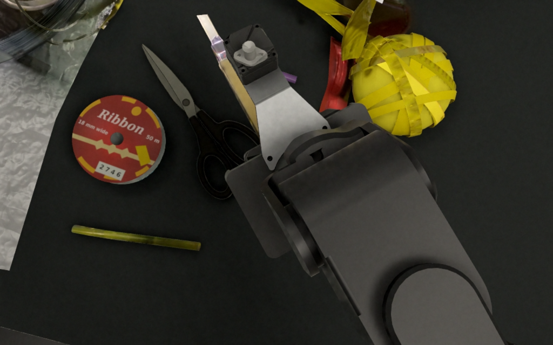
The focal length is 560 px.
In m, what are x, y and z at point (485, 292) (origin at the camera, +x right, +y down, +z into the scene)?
(0.094, 0.054, 0.251)

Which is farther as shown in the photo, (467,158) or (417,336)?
(467,158)

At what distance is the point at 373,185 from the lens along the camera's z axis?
10.13 inches

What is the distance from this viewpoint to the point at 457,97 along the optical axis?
534 mm

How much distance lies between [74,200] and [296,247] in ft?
1.054

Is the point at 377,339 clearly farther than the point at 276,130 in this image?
No

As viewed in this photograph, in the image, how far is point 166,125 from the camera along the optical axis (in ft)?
1.734

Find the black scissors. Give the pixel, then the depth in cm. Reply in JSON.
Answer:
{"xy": [202, 136], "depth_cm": 51.7}

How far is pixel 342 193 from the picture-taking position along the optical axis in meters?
0.257

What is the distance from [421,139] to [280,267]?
18.0 centimetres

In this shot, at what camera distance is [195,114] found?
0.523 metres

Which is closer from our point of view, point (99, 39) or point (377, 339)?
point (377, 339)

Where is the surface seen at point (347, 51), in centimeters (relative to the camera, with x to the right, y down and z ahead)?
(6.3, -10.7, 49.5)

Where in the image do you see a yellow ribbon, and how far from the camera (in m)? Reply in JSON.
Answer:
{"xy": [342, 28], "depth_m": 0.507}

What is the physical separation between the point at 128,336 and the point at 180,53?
268 mm

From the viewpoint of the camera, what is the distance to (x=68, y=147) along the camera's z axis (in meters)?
0.525

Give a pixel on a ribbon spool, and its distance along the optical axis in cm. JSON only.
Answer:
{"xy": [117, 149], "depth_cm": 49.1}

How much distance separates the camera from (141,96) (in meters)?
0.532

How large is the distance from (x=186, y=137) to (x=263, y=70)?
0.203m

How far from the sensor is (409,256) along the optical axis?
0.252 meters
